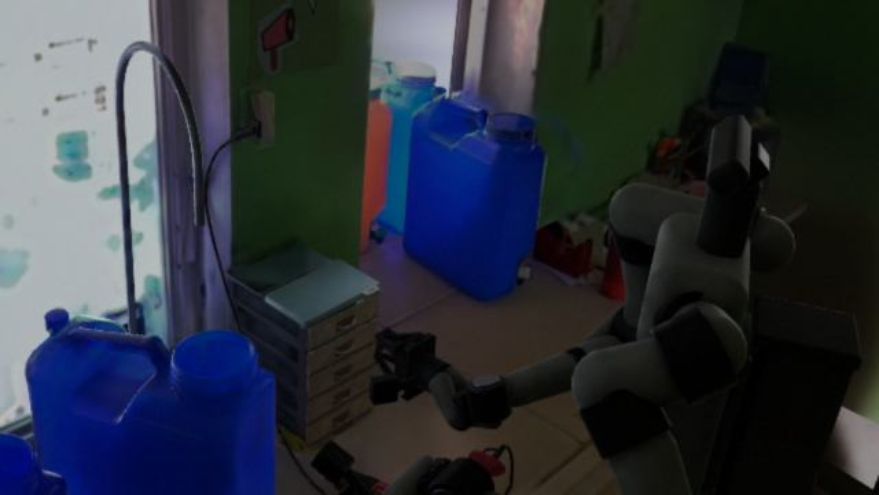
The estimated width of the blue jerrycan at pixel (475, 193) is 1 ft.
The blue jerrycan at pixel (475, 193) lies at a distance from the metal pipe at pixel (198, 168) of about 3 ft.
Between the metal pipe and the blue jerrycan at pixel (475, 193), the one lying at greater depth is the blue jerrycan.
